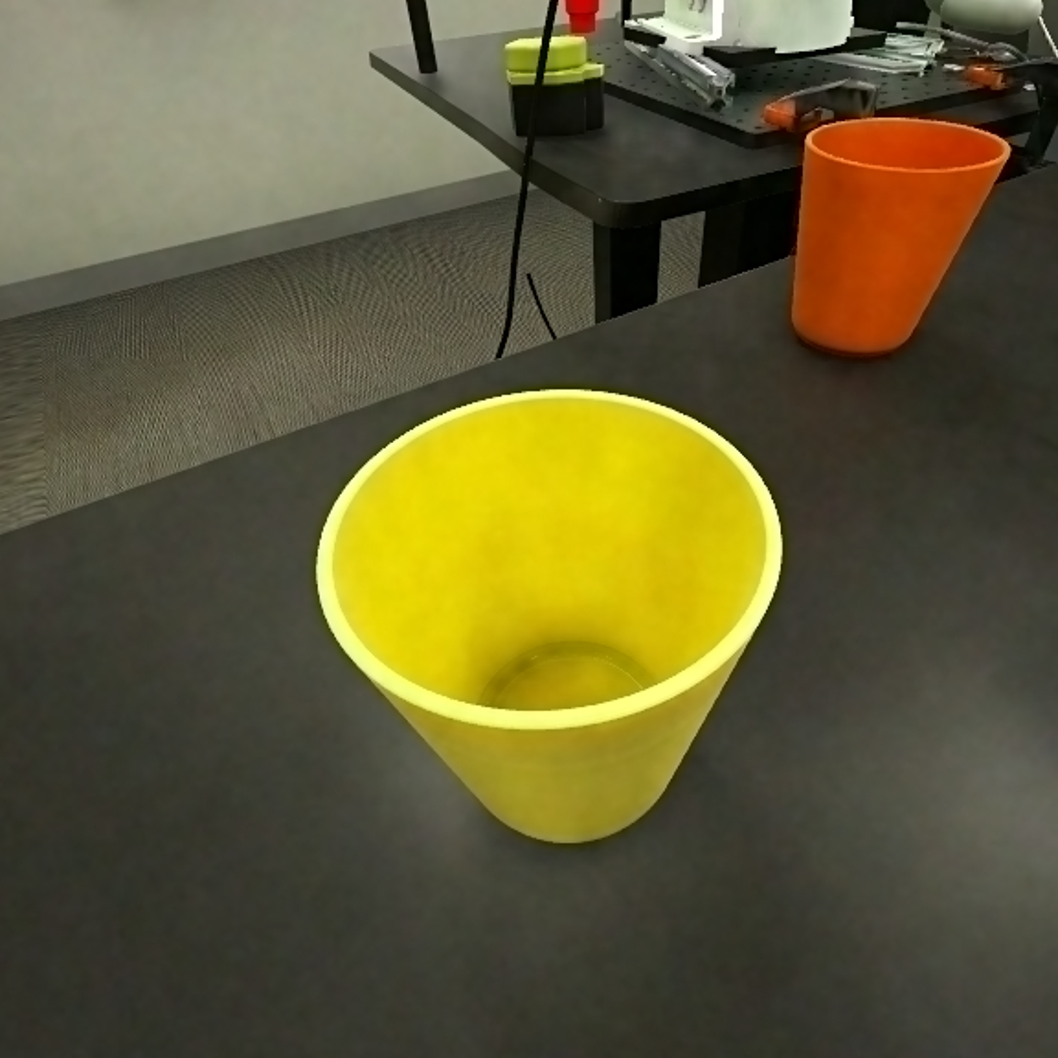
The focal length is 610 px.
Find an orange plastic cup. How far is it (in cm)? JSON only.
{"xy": [922, 193], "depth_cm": 22.9}
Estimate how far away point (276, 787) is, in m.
0.159
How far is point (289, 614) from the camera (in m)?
0.198
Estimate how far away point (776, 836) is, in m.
0.146
